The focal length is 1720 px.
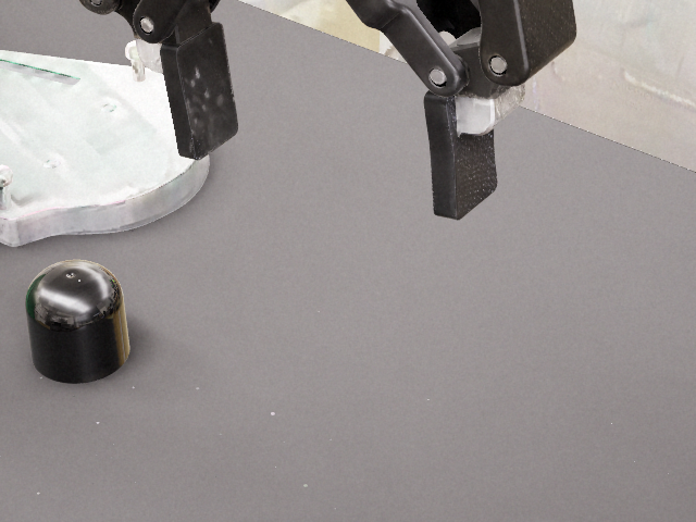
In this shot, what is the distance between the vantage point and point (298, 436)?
884 mm

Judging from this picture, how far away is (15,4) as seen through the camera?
1254 mm

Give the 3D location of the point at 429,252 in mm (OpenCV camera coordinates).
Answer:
(48, -5, 1010)

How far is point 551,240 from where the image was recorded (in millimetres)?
1019

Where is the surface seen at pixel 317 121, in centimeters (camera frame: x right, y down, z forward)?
(-2.0, -9.1, 112.6)

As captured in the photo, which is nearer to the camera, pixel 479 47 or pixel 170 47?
pixel 479 47

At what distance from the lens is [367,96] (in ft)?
3.776

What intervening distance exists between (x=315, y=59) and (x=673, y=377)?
390mm

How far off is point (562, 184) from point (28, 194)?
0.326m

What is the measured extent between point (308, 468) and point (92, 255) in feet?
0.727

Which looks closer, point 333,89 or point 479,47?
point 479,47

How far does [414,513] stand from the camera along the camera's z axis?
0.840m

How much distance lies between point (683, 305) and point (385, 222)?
18.5cm

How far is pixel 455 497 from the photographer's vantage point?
0.849 m

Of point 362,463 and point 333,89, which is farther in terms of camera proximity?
point 333,89

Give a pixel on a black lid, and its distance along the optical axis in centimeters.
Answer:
(85, 343), 90.3 centimeters

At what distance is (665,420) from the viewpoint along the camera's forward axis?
35.17 inches

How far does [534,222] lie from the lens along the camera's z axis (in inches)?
40.73
